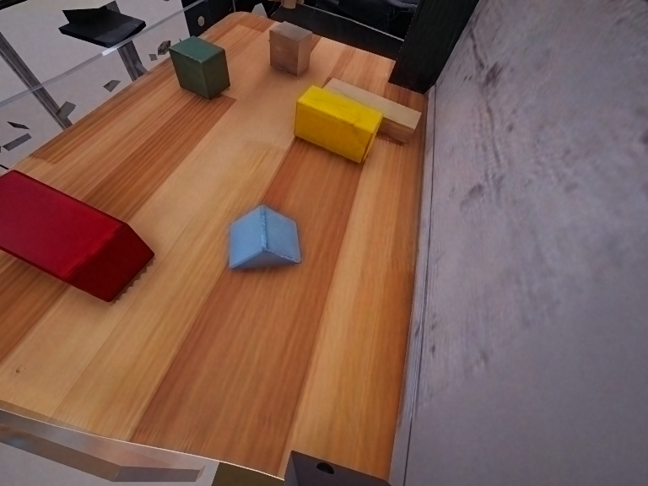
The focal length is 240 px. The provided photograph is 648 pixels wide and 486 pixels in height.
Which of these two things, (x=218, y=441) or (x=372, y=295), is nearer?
(x=218, y=441)

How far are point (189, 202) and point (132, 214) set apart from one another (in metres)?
0.03

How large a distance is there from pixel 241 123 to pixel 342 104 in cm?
8.2

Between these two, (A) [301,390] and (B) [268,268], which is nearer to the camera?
(A) [301,390]

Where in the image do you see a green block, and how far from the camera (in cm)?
(206, 75), 18.5 cm

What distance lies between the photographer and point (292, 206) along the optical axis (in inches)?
6.37

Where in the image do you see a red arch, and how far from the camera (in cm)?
(75, 244), 9.6 cm

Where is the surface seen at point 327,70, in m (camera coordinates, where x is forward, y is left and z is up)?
(0.260, -0.004, 0.185)

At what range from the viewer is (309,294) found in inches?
5.26

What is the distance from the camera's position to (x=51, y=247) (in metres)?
0.09

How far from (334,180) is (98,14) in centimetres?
34.5

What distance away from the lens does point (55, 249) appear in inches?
3.69

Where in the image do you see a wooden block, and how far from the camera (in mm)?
(295,55), 227 mm

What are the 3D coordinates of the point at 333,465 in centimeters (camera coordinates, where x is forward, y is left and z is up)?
(9.7, -0.4, -8.9)

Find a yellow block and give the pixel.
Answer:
[344, 124]

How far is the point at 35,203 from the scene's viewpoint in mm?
101

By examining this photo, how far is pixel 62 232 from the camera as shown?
0.10 m

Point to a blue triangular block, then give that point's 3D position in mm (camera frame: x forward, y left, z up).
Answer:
[255, 235], at (128, 36, 4)

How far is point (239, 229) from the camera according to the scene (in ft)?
0.45

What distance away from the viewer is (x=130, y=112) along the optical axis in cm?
17.9

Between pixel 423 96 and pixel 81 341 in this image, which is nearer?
pixel 81 341

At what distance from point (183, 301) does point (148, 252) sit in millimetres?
31
